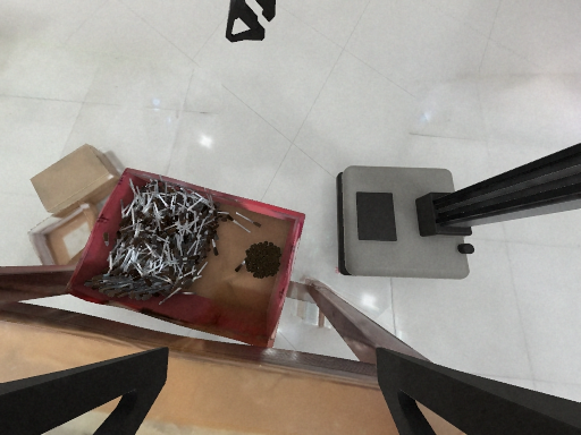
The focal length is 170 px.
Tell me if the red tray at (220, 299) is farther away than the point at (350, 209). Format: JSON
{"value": false}

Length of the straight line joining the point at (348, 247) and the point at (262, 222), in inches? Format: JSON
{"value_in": 18.2}

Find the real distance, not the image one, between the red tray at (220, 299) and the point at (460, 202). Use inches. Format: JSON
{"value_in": 28.2}

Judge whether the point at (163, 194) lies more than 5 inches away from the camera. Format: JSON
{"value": true}

